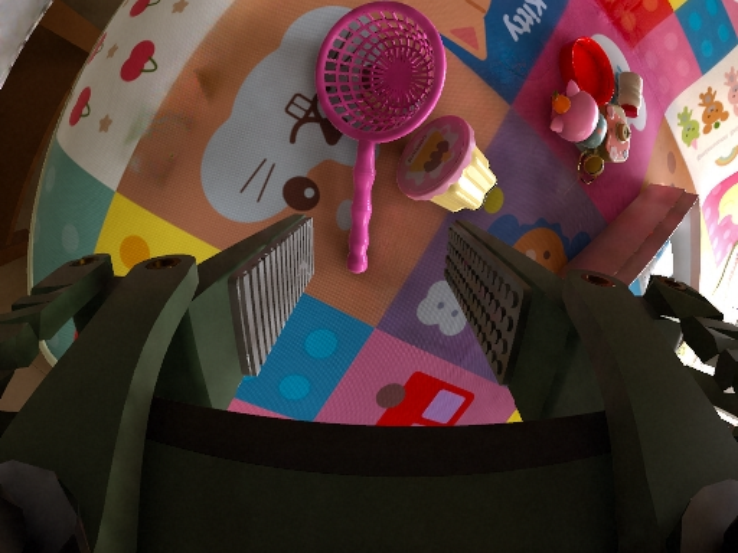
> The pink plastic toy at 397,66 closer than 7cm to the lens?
No
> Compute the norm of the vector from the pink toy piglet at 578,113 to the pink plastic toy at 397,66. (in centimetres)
14.3cm
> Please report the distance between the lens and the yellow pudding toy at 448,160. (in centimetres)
16.8cm
